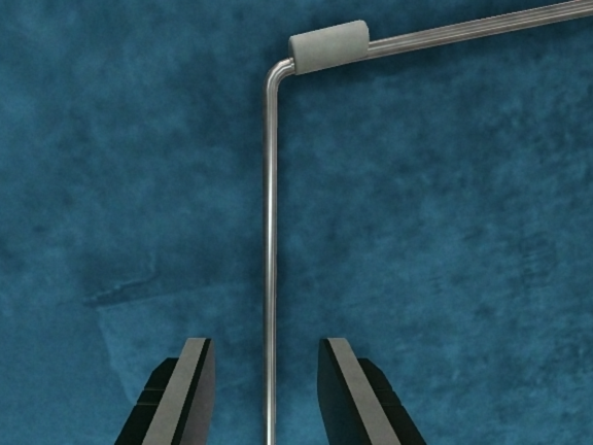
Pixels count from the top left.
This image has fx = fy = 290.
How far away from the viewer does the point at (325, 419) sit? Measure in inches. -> 3.1 inches
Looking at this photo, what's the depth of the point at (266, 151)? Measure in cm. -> 8.4 centimeters
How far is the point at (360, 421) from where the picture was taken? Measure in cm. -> 5.6 centimeters
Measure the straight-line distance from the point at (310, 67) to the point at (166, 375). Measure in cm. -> 9.0 centimeters
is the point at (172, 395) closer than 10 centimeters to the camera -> Yes
